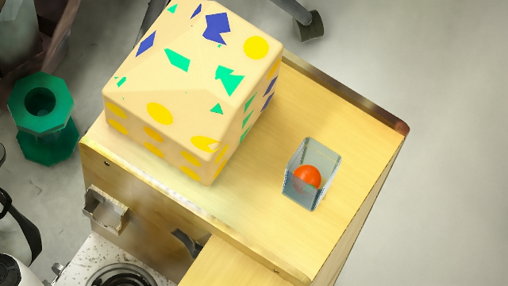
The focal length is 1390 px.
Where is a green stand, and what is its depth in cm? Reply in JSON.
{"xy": [53, 123], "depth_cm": 281.2}
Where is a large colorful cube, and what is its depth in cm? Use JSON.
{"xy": [187, 67], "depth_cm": 183.0}
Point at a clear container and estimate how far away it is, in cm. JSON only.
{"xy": [297, 189], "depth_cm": 190.0}
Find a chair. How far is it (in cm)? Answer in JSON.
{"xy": [304, 18], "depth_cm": 306.5}
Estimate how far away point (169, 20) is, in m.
1.89
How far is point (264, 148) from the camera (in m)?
1.98
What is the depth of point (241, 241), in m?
1.91
